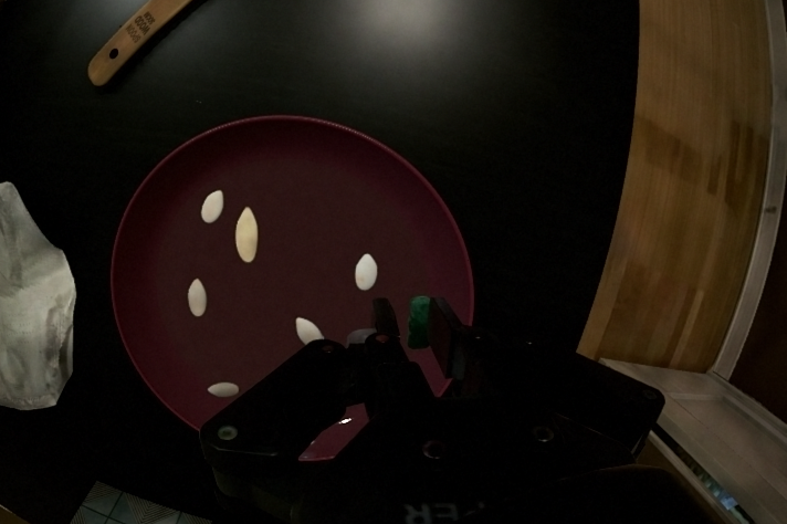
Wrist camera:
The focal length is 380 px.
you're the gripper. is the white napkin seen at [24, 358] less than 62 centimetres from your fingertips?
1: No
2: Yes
2
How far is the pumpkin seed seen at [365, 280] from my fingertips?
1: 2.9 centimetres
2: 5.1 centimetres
1
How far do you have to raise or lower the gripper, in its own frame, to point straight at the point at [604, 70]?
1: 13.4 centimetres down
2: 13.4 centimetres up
2
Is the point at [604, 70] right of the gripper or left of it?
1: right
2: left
1
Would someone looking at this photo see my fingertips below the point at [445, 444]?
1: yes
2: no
2
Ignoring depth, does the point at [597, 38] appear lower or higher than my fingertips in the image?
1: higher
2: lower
1
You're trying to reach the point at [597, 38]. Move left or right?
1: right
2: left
1
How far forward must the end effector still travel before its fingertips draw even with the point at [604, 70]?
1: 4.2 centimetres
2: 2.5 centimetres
2
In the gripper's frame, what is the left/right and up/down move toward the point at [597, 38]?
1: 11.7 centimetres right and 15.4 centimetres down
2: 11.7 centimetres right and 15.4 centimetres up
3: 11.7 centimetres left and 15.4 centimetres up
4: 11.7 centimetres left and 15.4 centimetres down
2
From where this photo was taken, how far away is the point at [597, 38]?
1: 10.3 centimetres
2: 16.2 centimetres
2
